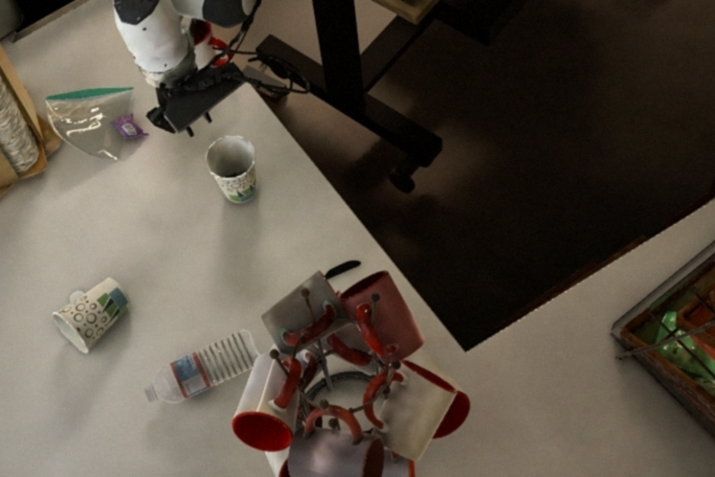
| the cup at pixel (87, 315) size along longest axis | 0.4 feet |
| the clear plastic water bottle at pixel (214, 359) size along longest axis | 0.6 feet |
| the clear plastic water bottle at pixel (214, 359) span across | 0.2 feet |
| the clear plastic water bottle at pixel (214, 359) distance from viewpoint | 5.7 feet |
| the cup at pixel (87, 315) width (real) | 0.2 feet |
